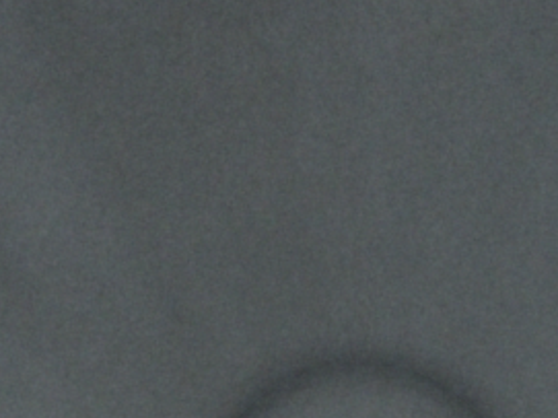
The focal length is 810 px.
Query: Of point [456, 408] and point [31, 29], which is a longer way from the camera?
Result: point [456, 408]
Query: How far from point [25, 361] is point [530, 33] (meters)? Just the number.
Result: 0.062
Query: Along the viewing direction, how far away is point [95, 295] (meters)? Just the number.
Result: 0.095
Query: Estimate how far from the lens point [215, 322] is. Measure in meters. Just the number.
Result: 0.121
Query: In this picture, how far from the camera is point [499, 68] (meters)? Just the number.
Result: 0.092
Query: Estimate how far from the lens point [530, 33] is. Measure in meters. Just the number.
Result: 0.087
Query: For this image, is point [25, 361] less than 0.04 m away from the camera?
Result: no
